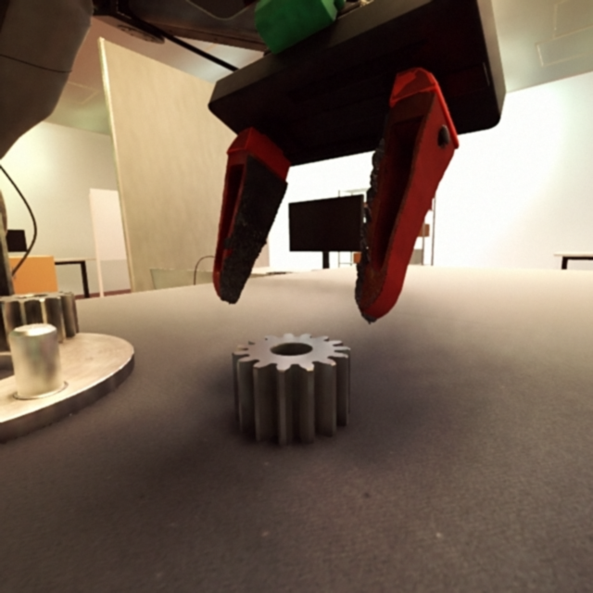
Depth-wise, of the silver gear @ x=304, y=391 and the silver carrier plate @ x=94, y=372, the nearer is the silver gear.
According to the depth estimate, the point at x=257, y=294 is 42.6 cm from the camera.
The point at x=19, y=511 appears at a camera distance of 8.3 cm.
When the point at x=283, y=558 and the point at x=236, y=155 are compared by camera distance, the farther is the point at x=236, y=155.
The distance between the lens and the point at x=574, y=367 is 16.7 cm.
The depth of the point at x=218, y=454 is 10.4 cm.
